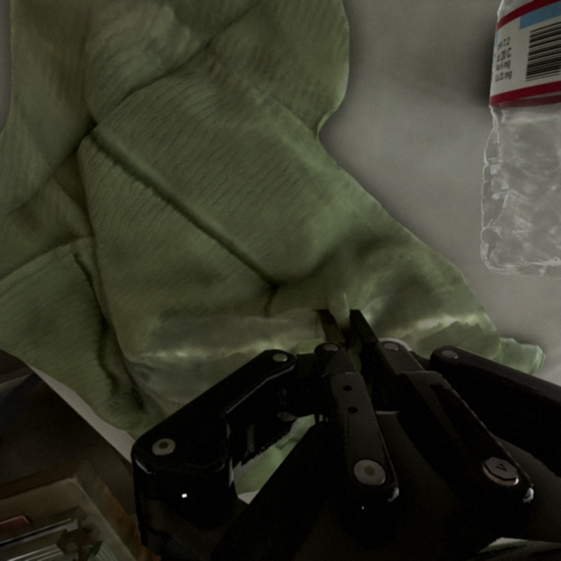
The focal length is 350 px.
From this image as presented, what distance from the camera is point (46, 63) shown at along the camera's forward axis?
0.574ft

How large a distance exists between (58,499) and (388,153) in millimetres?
407

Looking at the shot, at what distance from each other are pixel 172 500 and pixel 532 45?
219mm

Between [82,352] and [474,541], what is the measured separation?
20.8 centimetres

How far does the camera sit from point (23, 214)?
195 millimetres

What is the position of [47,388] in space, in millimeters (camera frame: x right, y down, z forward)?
(-554, 256, 835)

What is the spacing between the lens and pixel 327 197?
0.597 feet

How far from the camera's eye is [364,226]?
199 mm

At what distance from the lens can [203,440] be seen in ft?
0.27

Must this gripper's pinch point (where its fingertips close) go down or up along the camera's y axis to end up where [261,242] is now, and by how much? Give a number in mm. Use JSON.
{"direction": "up", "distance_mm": 42}

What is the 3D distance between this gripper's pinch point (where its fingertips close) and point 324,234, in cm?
4.9

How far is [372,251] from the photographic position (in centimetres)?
19.3

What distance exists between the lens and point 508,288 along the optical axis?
0.793 feet

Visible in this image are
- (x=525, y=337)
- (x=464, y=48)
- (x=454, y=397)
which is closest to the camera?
(x=454, y=397)

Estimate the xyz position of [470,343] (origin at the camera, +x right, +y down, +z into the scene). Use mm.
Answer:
(103, 34, 191)

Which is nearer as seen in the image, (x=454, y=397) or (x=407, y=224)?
(x=454, y=397)

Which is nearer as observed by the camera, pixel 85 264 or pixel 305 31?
pixel 305 31

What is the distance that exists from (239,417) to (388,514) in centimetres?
4.6

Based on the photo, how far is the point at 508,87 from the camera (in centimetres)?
16.8

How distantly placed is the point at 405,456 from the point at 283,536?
33 mm

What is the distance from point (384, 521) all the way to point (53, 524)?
15.03 inches

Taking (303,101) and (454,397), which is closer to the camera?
(454,397)

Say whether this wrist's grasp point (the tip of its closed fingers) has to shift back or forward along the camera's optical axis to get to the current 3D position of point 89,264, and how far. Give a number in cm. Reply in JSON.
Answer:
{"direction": "forward", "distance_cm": 2.9}

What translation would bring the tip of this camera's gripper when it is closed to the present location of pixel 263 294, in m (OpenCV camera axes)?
(-0.036, -0.015, 0.022)

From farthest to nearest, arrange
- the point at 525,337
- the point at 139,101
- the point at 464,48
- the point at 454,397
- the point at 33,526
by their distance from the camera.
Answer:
the point at 33,526
the point at 525,337
the point at 464,48
the point at 139,101
the point at 454,397

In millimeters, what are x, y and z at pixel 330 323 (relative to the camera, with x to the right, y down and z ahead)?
(21, 18, 148)

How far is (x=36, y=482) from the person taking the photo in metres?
0.33
